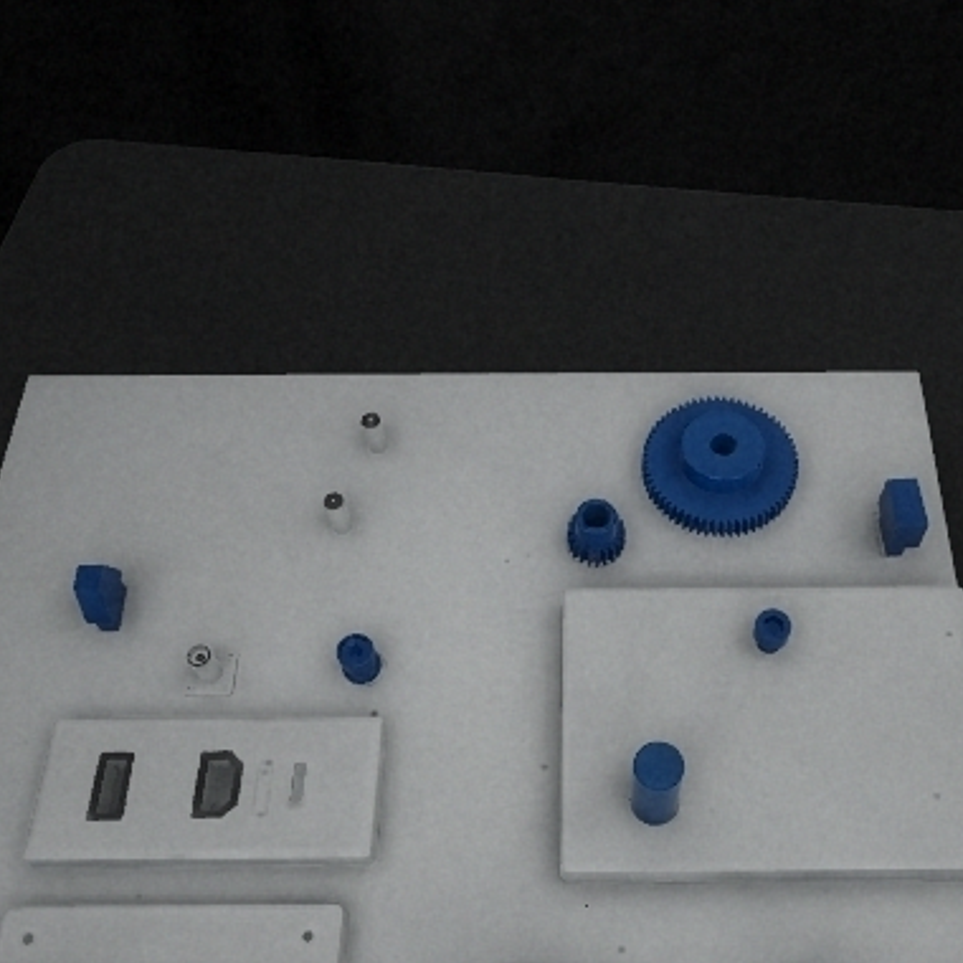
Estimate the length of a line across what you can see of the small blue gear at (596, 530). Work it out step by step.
Real size ~ 2.7 cm
Edges: (596, 499), (596, 567)
Apparent size = 567 - 499 = 68 px
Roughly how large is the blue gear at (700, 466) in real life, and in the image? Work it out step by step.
Real size ~ 6.3 cm
Edges: (641, 466), (798, 466)
Apparent size = 798 - 641 = 157 px
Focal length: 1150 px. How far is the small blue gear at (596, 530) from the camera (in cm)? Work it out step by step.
Depth = focal length * real size / apparent size = 1150 * 2.7 / 68 = 45.7 cm
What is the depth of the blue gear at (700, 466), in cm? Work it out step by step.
Depth = focal length * real size / apparent size = 1150 * 6.3 / 157 = 46.1 cm
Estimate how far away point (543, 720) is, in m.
0.420
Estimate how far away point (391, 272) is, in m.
0.537
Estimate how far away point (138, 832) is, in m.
0.390
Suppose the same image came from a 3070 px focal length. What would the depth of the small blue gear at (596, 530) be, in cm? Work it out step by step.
Depth = focal length * real size / apparent size = 3070 * 2.7 / 68 = 121.9 cm
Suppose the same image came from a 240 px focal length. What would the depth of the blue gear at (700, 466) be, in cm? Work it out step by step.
Depth = focal length * real size / apparent size = 240 * 6.3 / 157 = 9.6 cm
